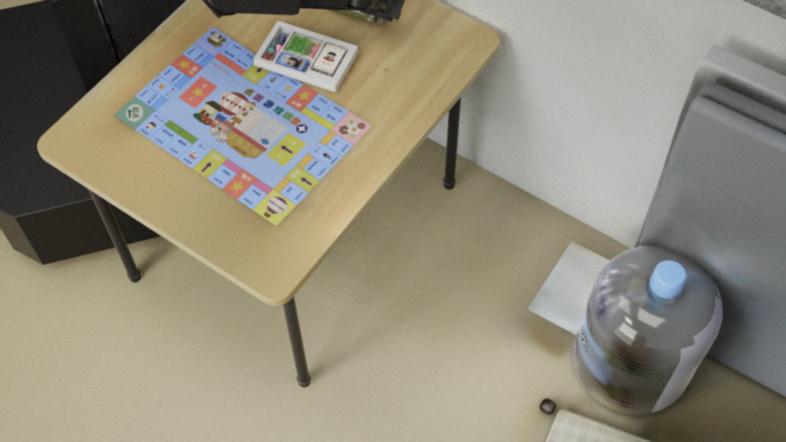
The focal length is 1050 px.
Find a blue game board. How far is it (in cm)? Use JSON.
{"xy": [246, 129], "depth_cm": 201.9}
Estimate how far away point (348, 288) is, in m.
2.419
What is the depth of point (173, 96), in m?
2.062
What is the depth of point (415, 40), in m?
2.136
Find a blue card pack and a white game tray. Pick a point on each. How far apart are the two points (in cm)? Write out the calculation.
Blue card pack: at (293, 64), depth ≈ 208.1 cm
White game tray: at (262, 63), depth ≈ 208.5 cm
Difference across the image ≈ 6.1 cm
Depth difference = 208.5 − 208.1 = 0.4 cm
Straight-line distance = √(difference across the image² + depth difference²) = √(6.1² + 0.4²) = 6.1 cm
